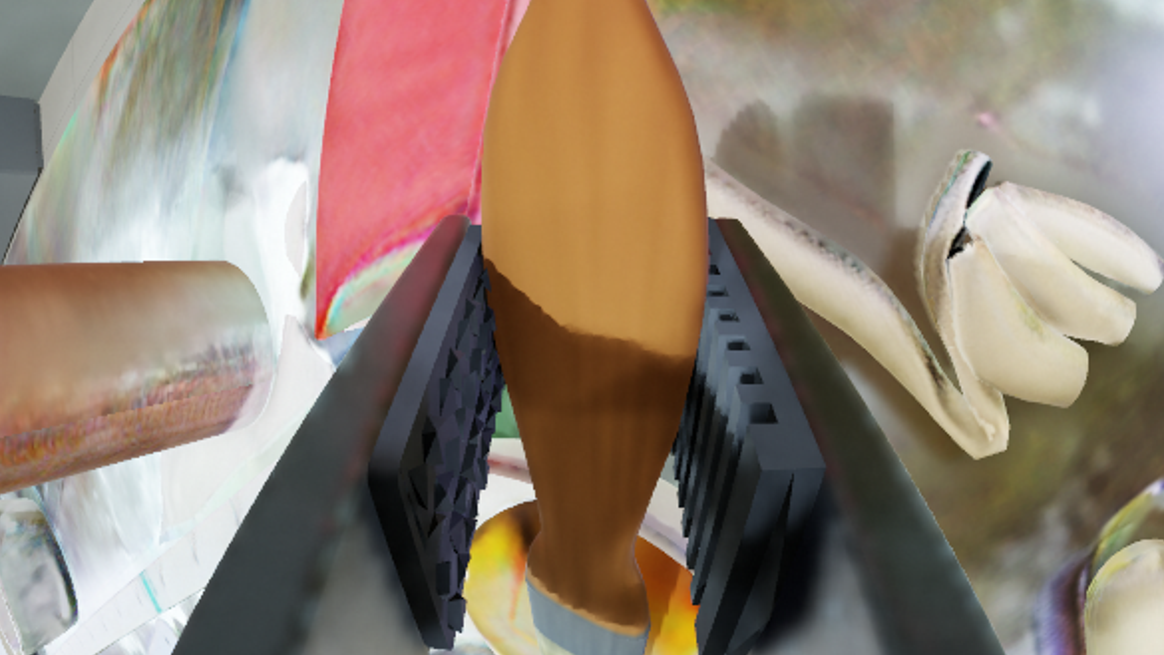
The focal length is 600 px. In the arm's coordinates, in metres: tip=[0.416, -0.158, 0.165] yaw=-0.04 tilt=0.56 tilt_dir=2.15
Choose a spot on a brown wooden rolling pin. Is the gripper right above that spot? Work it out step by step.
Brown wooden rolling pin: pixel (76, 371)
Where the gripper would land: (715, 282)
Gap right in the image ≈ -0.180 m
Gap up in the image ≈ -0.027 m
Image right, in the arm's axes = (cos(yaw), sin(yaw)) = (cos(-0.04), sin(-0.04)) = (0.999, -0.040)
Image up, in the arm's axes = (-sin(yaw), cos(yaw)) = (0.040, 0.999)
Move = gap right * image right + gap up * image up = -0.180 * (0.999, -0.040) + (-0.027) * (0.040, 0.999) = (-0.181, -0.020) m
Goal = tip + move = (0.416, -0.158) + (-0.181, -0.020) = (0.235, -0.178) m
Distance to move = sqrt((-0.181)^2 + (-0.020)^2) = 0.182 m
Lined up (within 0.02 m)? 0.182 >= 0.02, so no
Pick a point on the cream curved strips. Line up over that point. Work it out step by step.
Cream curved strips: pixel (1009, 335)
Where the gripper would land: (715, 282)
Gap right in the image ≈ 0.081 m
Gap up in the image ≈ -0.010 m
Image right, in the arm's axes = (cos(yaw), sin(yaw)) = (cos(-0.04), sin(-0.04)) = (0.999, -0.040)
Image up, in the arm's axes = (-sin(yaw), cos(yaw)) = (0.040, 0.999)
Move = gap right * image right + gap up * image up = 0.081 * (0.999, -0.040) + (-0.010) * (0.040, 0.999) = (0.081, -0.013) m
Goal = tip + move = (0.416, -0.158) + (0.081, -0.013) = (0.497, -0.171) m
Distance to move = sqrt(0.081^2 + (-0.013)^2) = 0.082 m
Lined up before the move (within 0.02 m)? 0.082 >= 0.02, so no
